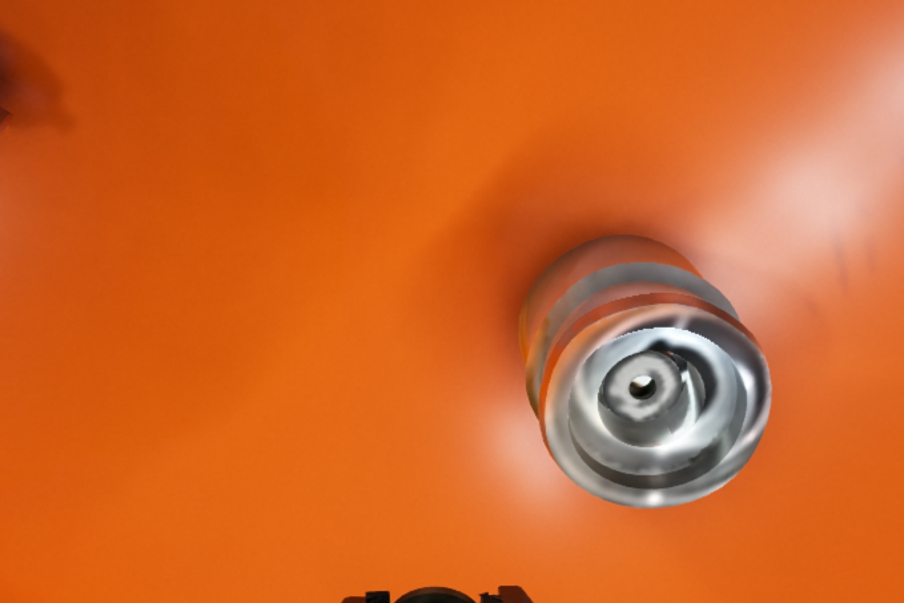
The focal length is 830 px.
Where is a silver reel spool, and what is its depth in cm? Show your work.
Position in the image: (646, 285)
Opposite edges: (555, 261), (718, 488)
Size in the image = sqrt((718 - 555)**2 + (488 - 261)**2) = 279 px
Real size ~ 4.2 cm
Distance = focal length * real size / size in the image = 830 * 4.2 / 279 = 12.5 cm
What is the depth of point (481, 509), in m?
0.157
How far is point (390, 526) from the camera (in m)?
0.159
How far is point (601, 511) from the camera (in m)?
0.157
